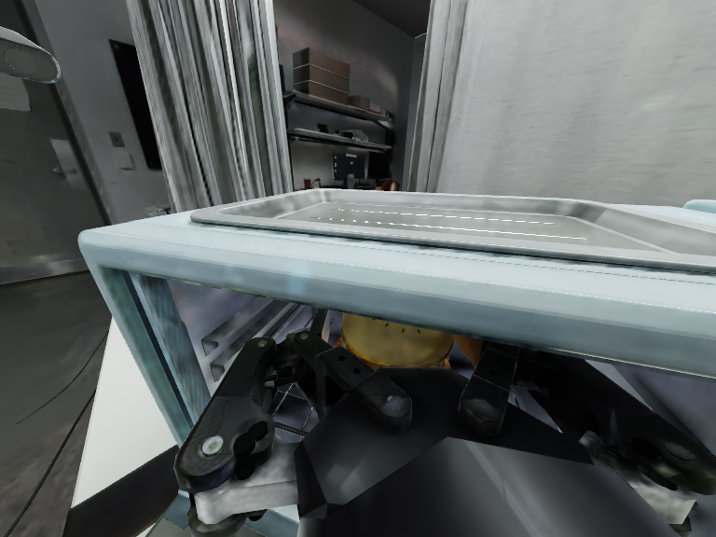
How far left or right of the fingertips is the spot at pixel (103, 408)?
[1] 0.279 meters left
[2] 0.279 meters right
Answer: [1] 0.279 meters left
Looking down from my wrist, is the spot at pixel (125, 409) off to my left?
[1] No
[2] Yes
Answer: [2] Yes
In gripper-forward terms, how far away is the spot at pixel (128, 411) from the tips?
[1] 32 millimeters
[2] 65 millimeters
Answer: [1] 32 millimeters
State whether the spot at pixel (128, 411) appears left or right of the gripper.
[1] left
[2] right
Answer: [1] left
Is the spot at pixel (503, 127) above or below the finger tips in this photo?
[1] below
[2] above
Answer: [2] above
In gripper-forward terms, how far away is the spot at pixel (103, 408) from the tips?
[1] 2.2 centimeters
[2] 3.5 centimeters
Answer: [2] 3.5 centimeters
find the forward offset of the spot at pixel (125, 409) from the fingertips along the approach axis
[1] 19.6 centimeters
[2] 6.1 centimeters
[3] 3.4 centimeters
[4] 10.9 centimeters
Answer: [3] 3.4 centimeters
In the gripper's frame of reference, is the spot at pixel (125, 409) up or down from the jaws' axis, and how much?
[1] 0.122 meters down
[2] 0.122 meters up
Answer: [1] 0.122 meters down
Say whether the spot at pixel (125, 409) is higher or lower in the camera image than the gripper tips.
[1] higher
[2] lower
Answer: [2] lower
